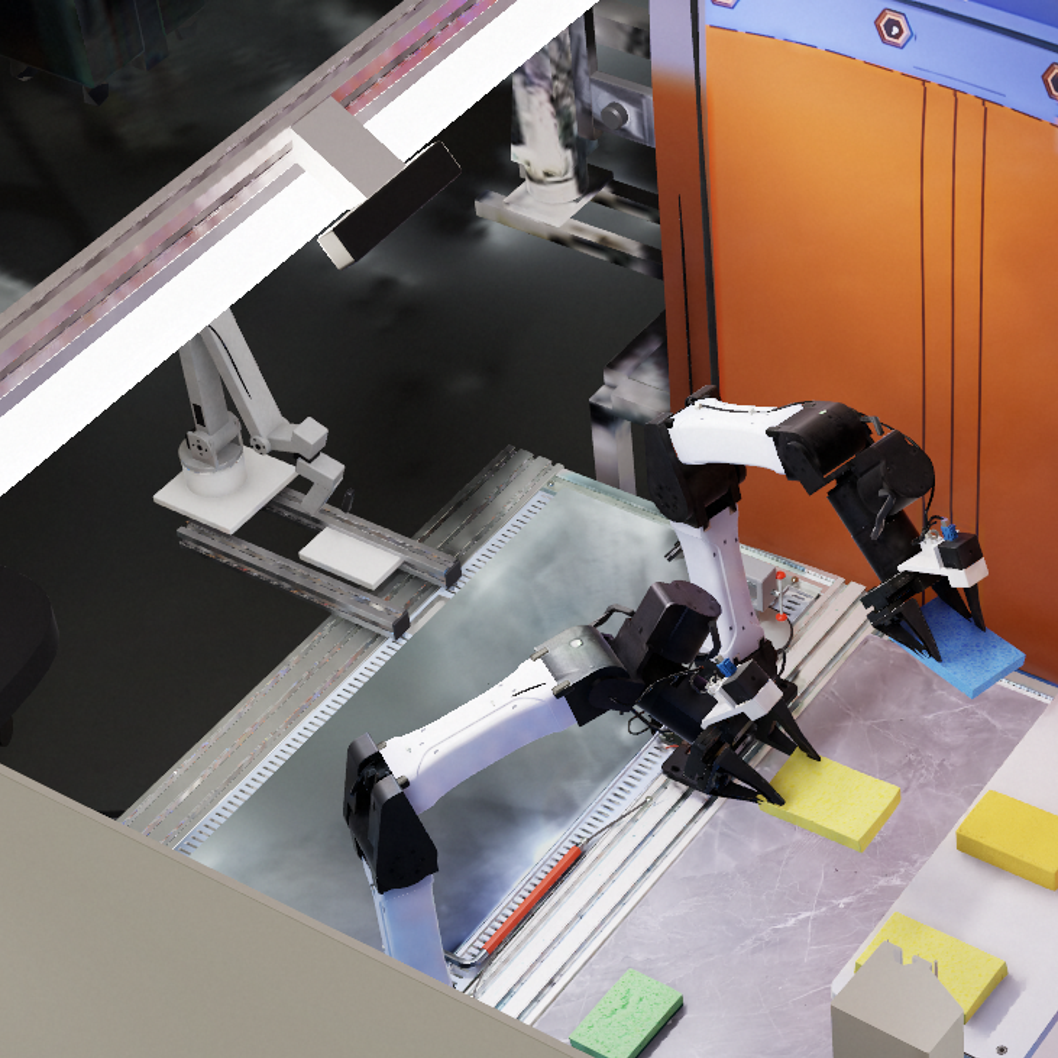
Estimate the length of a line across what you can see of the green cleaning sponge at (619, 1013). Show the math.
Actual size ≈ 7.3 cm
Endpoints: (602, 998), (651, 1041)
Size in the image = sqrt((651 - 602)^2 + (1041 - 998)^2) = 65 px
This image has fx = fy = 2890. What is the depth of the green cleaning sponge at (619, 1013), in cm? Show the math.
Distance from the camera = focal length * actual size / size in the image = 2890 * 7.3 / 65 = 324.6 cm
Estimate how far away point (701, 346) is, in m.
3.474
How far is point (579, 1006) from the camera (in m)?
3.142
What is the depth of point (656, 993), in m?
3.123
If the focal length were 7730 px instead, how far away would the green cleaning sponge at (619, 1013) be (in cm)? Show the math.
Distance from the camera = focal length * actual size / size in the image = 7730 * 7.3 / 65 = 868.1 cm
